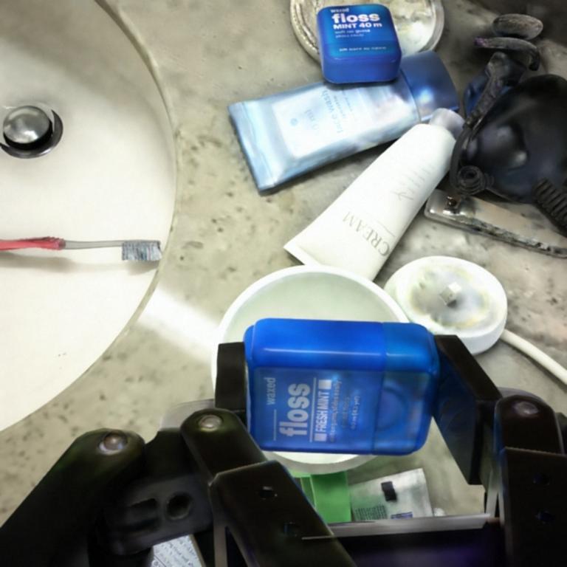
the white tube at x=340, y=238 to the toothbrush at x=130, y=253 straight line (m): 0.17
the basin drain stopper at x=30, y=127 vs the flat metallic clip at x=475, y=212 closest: flat metallic clip
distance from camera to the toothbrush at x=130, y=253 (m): 0.43
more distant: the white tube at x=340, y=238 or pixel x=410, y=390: white tube at x=340, y=238
